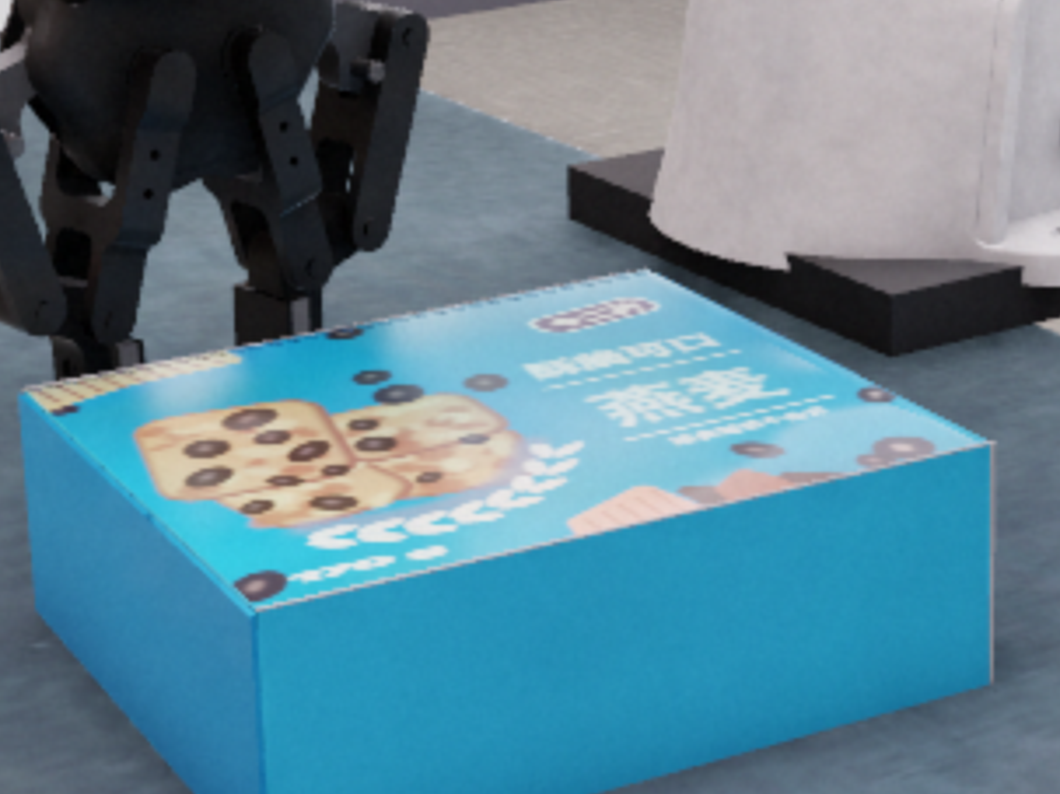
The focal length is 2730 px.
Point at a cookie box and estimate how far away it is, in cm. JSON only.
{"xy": [278, 550], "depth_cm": 50.7}
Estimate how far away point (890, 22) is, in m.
0.778
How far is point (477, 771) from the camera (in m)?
0.512
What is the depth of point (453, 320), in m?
0.635
